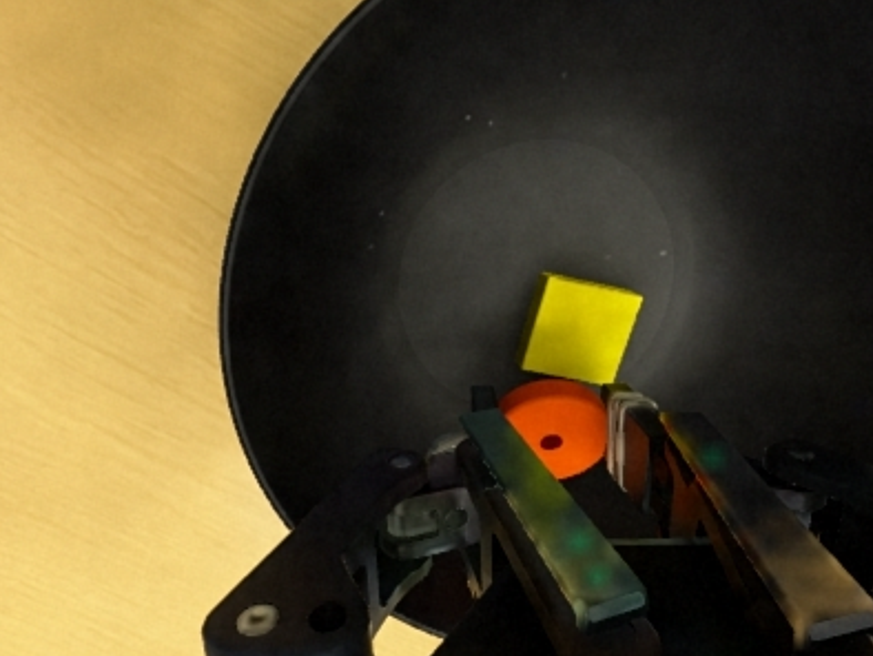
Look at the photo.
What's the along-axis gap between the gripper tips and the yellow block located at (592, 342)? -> Looks like 0.012 m.
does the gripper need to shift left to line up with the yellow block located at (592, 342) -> No
